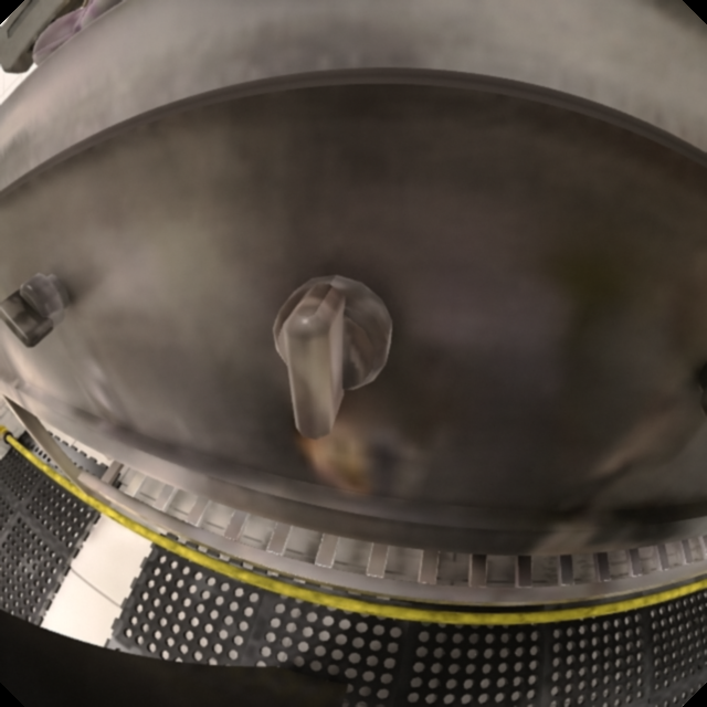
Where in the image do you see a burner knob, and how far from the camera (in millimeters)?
(44,313), 121 millimeters

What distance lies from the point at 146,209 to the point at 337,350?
92 millimetres

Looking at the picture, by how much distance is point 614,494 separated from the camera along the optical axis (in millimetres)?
142

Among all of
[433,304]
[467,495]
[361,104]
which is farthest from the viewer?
[467,495]

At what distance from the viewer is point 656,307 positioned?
7.9cm

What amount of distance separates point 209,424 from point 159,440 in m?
0.071

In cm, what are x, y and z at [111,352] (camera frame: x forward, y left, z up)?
(15.8, 14.1, 0.0)

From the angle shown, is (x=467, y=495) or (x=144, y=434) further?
(x=144, y=434)

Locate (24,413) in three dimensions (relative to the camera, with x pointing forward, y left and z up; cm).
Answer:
(43.5, 67.3, -12.3)

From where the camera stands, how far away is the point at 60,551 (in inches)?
20.26

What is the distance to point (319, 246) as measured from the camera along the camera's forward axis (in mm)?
97

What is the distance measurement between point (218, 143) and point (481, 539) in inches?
9.07

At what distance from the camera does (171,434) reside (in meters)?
0.195

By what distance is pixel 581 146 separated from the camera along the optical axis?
0.061 meters

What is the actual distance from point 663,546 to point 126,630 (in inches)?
46.38

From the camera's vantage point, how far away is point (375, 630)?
0.496 m

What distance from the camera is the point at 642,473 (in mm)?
127

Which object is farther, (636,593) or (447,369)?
(636,593)
